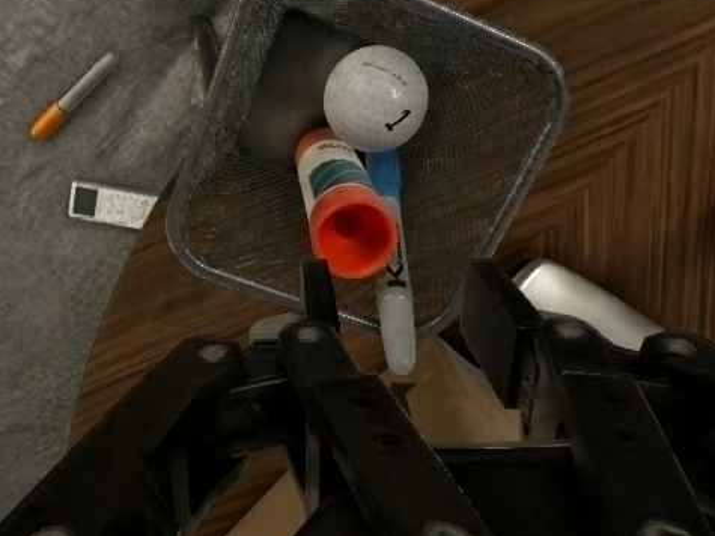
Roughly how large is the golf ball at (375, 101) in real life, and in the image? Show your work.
Physical span ~ 4.1 cm
Opposite edges: (375, 45), (375, 151)
Span in pixels = 151 - 45 = 106 px
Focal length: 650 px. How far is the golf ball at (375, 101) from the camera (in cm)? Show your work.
Depth = focal length * physical span / span in pixels = 650 * 4.1 / 106 = 25.1 cm
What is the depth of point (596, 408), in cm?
9.7
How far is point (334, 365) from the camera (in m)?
0.115
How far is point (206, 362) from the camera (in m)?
0.117
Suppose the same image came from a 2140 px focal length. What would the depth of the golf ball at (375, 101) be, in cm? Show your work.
Depth = focal length * physical span / span in pixels = 2140 * 4.1 / 106 = 82.8 cm
